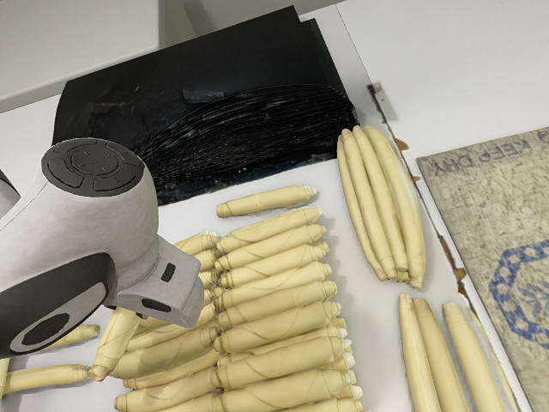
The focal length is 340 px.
The camera's distance to the pale dough roll at (125, 369) comes out to 51.7 cm.
Seen from the camera, the spot at pixel (165, 323) lies at a depth of 53.3 cm.
The spot at pixel (130, 318) sits 46.4 cm from the camera.
Comparing the spot at pixel (20, 254) and the spot at pixel (41, 7), the smaller distance from the camera belongs to the spot at pixel (20, 254).
Along the camera's viewing axis, the spot at pixel (157, 65) is 86.3 cm out.
Along the camera's viewing axis, the spot at pixel (426, 233) is 56.7 cm out.
